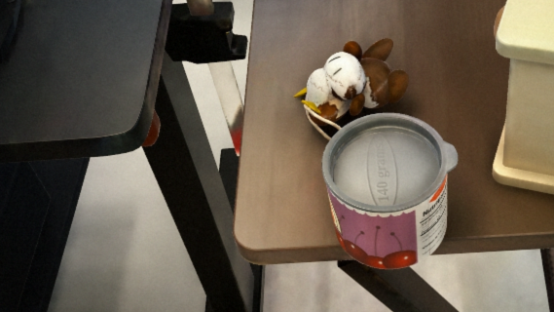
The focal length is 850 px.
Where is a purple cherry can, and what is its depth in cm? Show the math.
Position in the image: (372, 235)
Edges: (335, 228), (446, 219)
Size in pixels = sqrt((446 - 335)^2 + (228 - 219)^2) = 111 px
Physical size ≈ 6.1 cm
Depth = focal length * physical size / size in pixels = 850 * 6.1 / 111 = 46.7 cm
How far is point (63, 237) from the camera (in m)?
1.166
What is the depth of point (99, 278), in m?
1.343
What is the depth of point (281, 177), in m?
0.514
